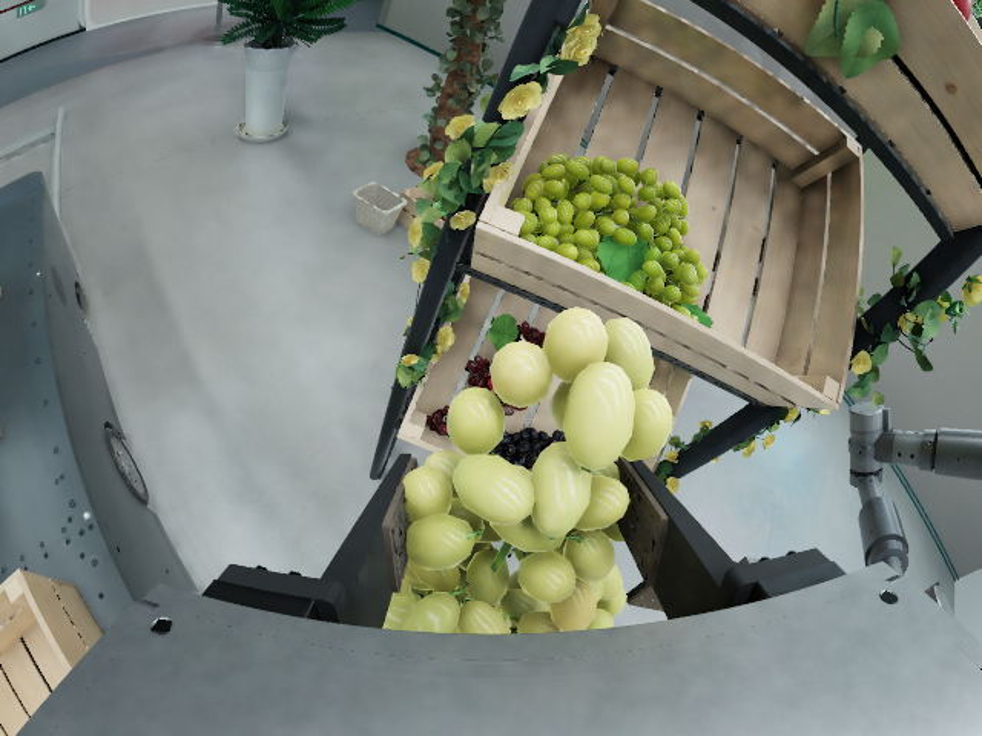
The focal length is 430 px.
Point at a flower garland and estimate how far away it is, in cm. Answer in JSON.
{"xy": [407, 371], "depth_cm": 60.4}
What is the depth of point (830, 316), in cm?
41.1
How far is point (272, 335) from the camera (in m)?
1.200
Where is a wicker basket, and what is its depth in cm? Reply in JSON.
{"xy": [372, 198], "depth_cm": 161.8}
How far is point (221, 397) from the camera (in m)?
1.034
